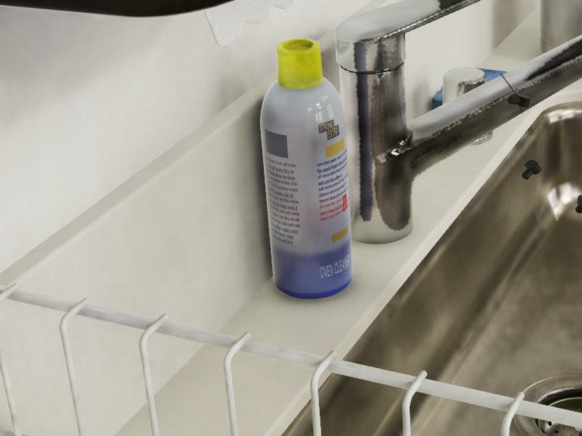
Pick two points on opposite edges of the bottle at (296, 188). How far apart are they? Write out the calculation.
True size: about 6.2 cm
Edge pixels: (266, 190), (348, 186)
Size in pixels = sqrt((348 - 266)^2 + (190 - 186)^2) = 82 px
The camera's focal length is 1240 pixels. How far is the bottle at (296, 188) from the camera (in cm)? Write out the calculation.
Distance from the camera = focal length * true size / size in pixels = 1240 * 6.2 / 82 = 93.8 cm
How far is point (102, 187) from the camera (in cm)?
79.1
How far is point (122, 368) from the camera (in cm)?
81.9
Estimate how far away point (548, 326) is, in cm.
118.7
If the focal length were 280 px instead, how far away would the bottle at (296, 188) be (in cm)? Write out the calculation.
Distance from the camera = focal length * true size / size in pixels = 280 * 6.2 / 82 = 21.2 cm
